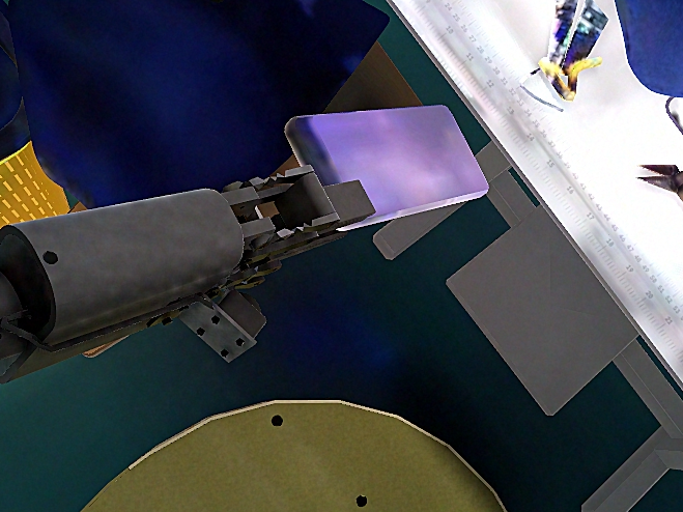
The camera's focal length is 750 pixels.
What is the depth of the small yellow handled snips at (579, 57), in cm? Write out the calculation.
Actual span ≈ 4.2 cm
Edges: (549, 44), (598, 66)
Span in pixels = √((598 − 549)² + (66 − 44)²) = 54 px
Distance = focal length × actual span ÷ span in pixels = 750 × 4.2 ÷ 54 = 58.3 cm
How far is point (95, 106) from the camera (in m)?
0.626
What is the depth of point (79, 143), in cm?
61.9
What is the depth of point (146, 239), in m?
0.305
